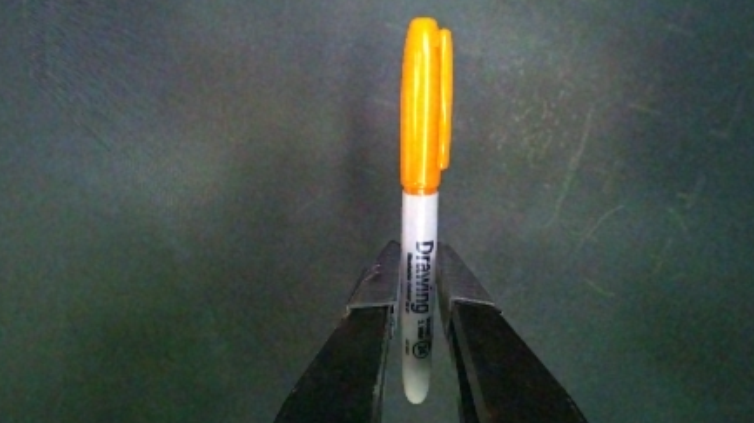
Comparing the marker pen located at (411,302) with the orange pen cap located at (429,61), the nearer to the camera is the orange pen cap.
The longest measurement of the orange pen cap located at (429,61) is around 5cm.
